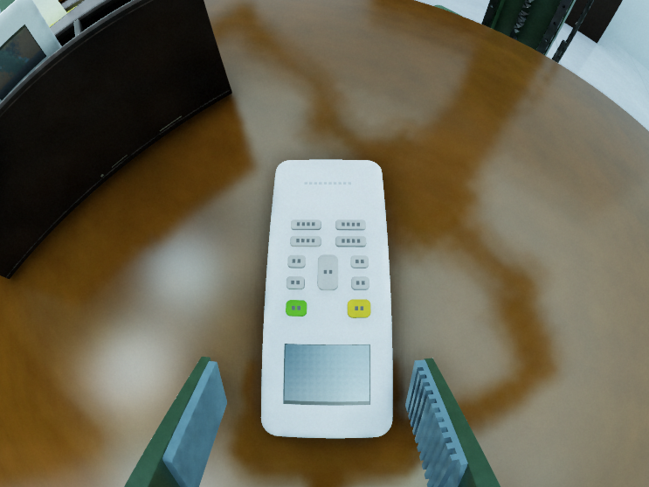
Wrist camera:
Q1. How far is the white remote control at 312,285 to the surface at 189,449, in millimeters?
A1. 82 millimeters

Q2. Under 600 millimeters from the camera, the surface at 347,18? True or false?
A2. True

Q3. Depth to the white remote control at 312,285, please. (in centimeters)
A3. 13.0 centimeters

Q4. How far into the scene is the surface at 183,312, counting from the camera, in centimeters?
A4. 14.1 centimeters

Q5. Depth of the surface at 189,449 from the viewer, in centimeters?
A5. 6.9 centimeters

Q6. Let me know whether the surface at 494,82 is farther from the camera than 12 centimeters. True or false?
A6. True

